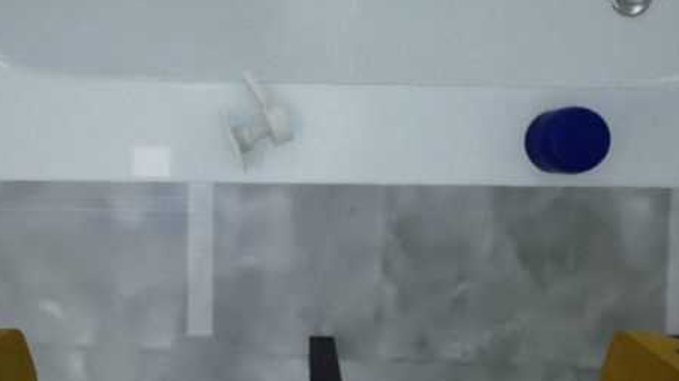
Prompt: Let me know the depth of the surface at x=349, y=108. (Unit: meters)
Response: About 0.378m.

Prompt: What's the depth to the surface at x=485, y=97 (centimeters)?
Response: Estimated at 38.4cm.

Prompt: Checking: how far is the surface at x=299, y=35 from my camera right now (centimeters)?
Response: About 75.0cm.

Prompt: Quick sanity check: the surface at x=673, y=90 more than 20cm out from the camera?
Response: Yep

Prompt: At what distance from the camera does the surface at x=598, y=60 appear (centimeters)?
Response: 88.1cm from the camera.

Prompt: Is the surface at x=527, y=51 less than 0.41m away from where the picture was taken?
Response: Nope

